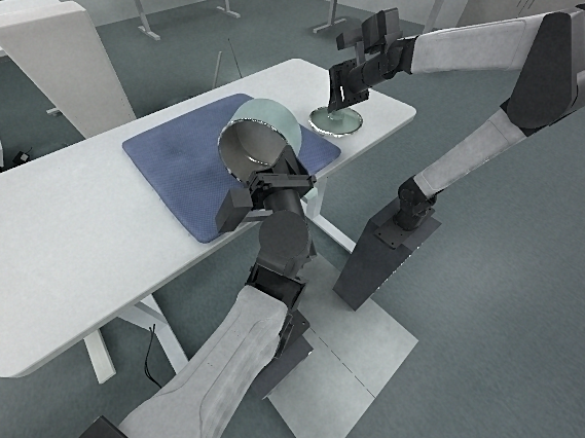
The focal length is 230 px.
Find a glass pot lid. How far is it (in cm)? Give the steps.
Position in the image: (352, 124)
Endpoints: (308, 120), (362, 123)
Span in pixels = √((362 - 308)² + (123 - 120)²) = 54 px
Real span ≈ 16.6 cm
Depth = focal length × real span / span in pixels = 230 × 16.6 / 54 = 70.7 cm
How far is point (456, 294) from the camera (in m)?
1.174
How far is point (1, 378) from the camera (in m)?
1.029
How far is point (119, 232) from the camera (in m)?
0.516
